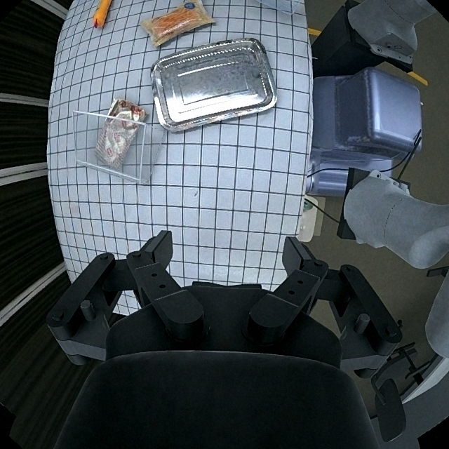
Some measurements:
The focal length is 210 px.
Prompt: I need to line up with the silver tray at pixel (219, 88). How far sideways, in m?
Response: left by 0.022 m

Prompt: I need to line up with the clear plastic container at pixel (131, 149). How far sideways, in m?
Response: left by 0.193 m

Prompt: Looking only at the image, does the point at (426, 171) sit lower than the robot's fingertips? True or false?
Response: false

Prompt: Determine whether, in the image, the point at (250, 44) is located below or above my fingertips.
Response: above

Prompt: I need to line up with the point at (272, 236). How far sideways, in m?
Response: right by 0.101 m

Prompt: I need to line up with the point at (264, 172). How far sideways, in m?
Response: right by 0.073 m

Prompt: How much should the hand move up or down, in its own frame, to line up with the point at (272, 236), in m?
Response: down by 0.122 m

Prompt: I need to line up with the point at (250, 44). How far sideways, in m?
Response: right by 0.045 m

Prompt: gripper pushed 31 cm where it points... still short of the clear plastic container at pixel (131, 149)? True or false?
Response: false

